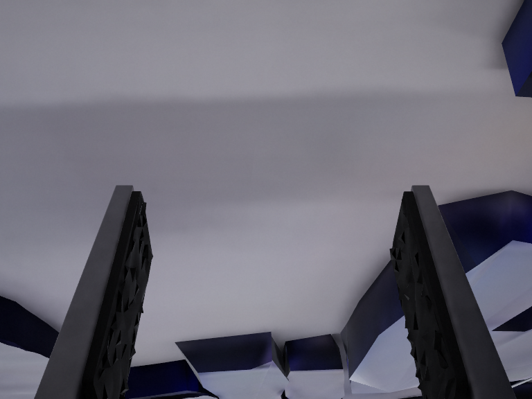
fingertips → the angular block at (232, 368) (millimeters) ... 305
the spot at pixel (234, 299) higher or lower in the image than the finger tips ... lower
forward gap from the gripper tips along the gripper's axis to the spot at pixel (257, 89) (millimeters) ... 60
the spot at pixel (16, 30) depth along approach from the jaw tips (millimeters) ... 44
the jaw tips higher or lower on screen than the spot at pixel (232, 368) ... higher
